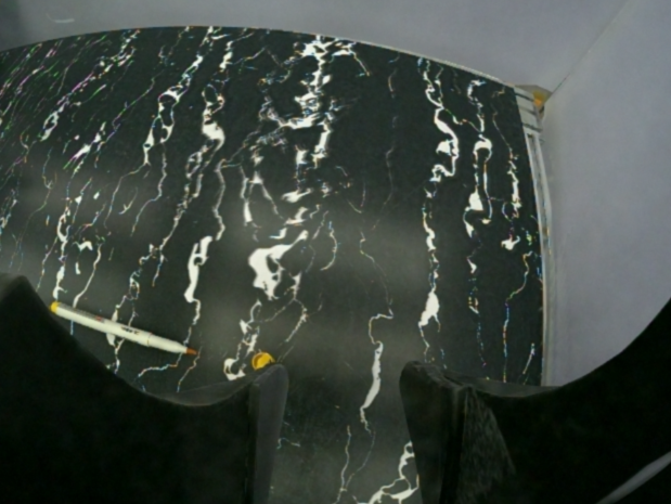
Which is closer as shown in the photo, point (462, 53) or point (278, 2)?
point (278, 2)

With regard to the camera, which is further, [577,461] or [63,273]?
[63,273]

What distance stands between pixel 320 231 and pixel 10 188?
13.56 inches

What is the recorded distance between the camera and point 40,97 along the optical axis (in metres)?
0.281

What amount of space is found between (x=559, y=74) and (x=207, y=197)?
463 millimetres

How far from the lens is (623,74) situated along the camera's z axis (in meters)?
0.216

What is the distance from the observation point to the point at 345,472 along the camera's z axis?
200 mm

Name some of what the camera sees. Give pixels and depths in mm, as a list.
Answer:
- white pen (92,319): 204 mm

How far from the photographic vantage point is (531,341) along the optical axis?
247 mm

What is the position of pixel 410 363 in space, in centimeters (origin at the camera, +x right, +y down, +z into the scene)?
(2.6, 3.9, 11.2)

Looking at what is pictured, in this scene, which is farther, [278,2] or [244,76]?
[278,2]

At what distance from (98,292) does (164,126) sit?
165 mm

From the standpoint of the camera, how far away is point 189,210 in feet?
0.828

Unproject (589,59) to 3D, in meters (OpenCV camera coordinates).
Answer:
(0.317, -0.242, 0.287)

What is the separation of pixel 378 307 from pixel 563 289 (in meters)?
0.177

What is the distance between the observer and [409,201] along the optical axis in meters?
0.278

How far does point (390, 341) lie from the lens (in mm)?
236

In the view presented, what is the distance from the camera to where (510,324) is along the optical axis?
250mm
